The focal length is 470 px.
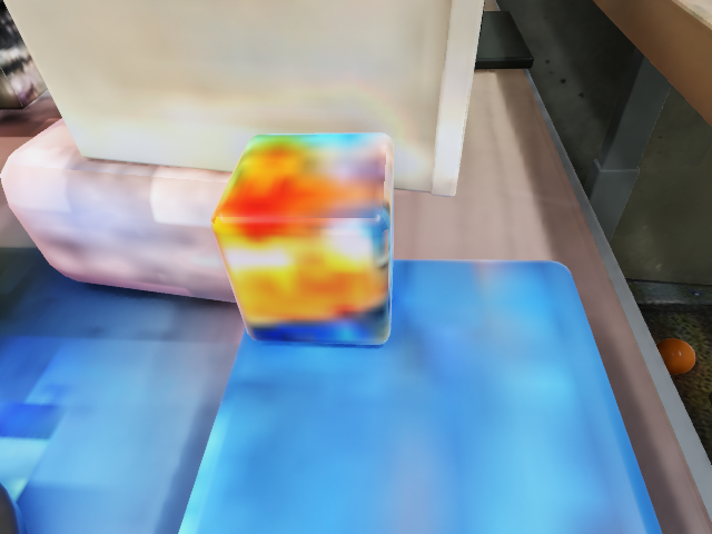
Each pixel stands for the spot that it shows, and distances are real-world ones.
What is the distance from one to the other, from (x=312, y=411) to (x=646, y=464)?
0.098 meters

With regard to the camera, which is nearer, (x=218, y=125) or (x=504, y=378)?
(x=504, y=378)

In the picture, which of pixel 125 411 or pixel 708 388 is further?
pixel 708 388

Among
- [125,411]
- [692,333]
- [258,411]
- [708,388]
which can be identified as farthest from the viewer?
[692,333]

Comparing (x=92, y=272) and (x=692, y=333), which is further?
(x=692, y=333)

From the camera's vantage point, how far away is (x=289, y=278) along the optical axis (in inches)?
3.89

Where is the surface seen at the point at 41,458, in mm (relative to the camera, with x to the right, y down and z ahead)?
(-95, 58, 141)

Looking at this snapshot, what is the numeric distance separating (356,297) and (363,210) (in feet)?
0.070

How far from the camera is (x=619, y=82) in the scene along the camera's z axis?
0.885 metres

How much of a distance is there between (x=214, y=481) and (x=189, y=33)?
0.102 meters

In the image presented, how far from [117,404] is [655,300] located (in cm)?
129.3

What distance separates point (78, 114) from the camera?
0.138 meters

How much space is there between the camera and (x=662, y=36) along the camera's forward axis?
18.7 centimetres

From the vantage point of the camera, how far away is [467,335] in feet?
0.381

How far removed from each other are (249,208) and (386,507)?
63 mm

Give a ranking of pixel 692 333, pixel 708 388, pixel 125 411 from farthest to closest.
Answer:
pixel 692 333 → pixel 708 388 → pixel 125 411

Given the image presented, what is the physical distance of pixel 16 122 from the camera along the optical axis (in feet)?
1.019

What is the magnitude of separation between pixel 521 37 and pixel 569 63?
625 millimetres

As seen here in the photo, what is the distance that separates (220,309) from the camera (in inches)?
7.12

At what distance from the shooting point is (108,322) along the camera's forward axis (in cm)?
17.9

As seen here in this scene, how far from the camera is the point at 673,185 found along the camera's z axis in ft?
3.356

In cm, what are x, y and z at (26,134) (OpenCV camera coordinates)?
(-21.1, -8.5, 29.8)

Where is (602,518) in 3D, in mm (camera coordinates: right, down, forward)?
(45, 46, 85)
